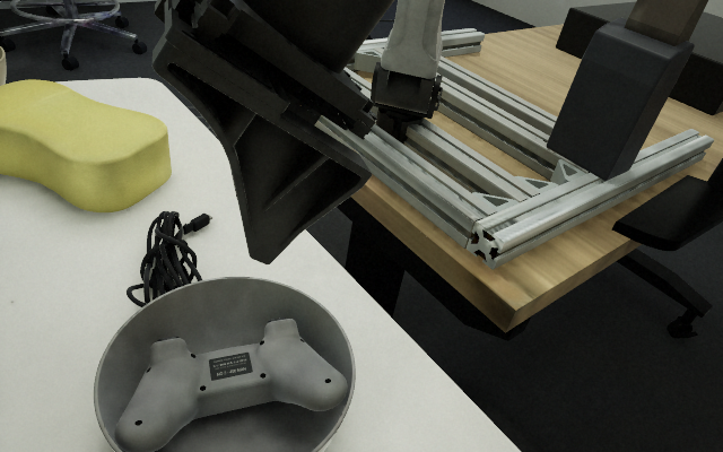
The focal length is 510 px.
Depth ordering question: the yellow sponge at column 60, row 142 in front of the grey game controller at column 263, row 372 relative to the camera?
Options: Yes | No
No
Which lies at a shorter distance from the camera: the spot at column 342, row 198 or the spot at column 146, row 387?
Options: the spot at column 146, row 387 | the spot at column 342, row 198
the spot at column 342, row 198
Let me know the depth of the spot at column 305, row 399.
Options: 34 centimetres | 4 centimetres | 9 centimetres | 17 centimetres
34 centimetres
